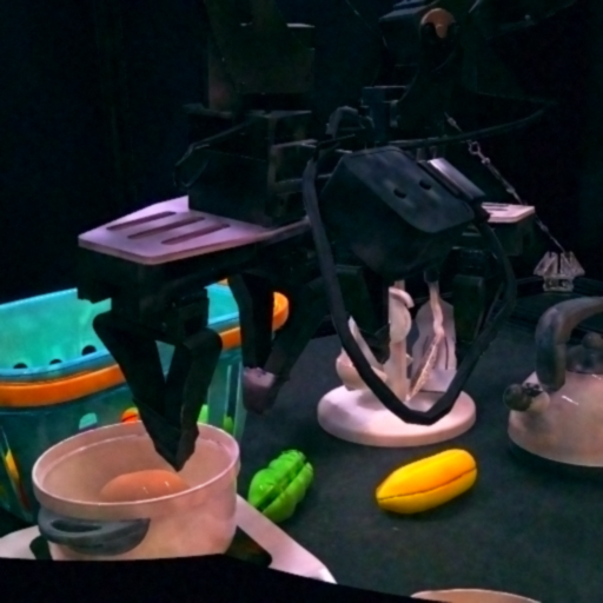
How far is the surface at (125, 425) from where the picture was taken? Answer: That's 565 millimetres.
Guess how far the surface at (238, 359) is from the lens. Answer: 679 millimetres.
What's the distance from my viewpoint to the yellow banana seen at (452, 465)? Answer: Maybe 626 millimetres.
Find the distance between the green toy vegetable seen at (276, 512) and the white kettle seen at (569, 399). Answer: roughly 234 millimetres
